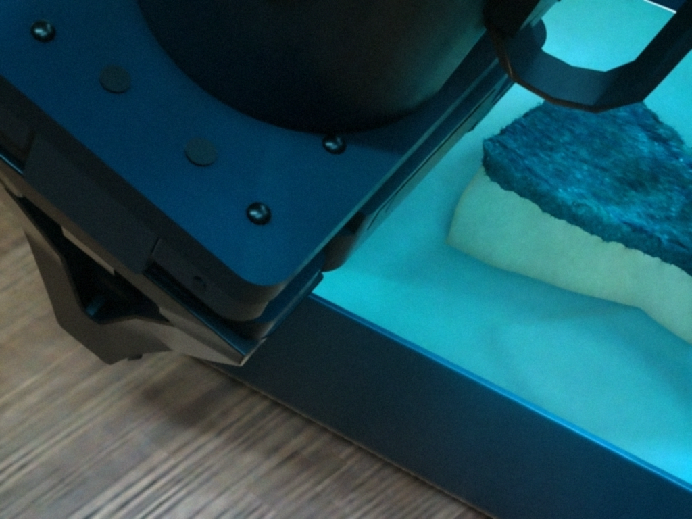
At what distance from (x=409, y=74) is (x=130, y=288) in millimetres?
99

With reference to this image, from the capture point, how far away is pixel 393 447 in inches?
16.17

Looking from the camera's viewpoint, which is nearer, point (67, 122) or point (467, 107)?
point (67, 122)

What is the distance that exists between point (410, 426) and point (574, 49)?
151 mm

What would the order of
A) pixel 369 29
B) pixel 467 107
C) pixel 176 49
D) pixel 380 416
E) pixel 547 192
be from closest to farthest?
pixel 369 29 → pixel 176 49 → pixel 467 107 → pixel 380 416 → pixel 547 192

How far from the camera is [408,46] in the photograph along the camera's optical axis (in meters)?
0.306

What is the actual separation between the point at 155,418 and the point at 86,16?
0.416 ft

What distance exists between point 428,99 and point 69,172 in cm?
6.0

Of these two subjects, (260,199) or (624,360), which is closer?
(260,199)

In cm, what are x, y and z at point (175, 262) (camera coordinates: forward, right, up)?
(31.6, -2.6, 0.0)

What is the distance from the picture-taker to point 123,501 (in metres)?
0.409

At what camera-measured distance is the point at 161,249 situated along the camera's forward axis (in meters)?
0.316

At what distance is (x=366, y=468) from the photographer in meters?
0.419

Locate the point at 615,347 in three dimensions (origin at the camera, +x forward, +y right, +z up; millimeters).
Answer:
(432, 57, -19)

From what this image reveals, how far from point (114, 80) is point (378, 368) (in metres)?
0.100

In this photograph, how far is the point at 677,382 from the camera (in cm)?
42.5

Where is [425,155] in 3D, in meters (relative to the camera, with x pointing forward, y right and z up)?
(0.338, 0.013, 0.017)

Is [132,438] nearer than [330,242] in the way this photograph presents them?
No

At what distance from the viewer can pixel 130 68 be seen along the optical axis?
319mm

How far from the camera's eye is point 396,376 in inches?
15.41

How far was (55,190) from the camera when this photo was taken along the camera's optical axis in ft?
1.063

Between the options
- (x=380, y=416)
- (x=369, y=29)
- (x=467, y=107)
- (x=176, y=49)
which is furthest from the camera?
(x=380, y=416)

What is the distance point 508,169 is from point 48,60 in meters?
0.150
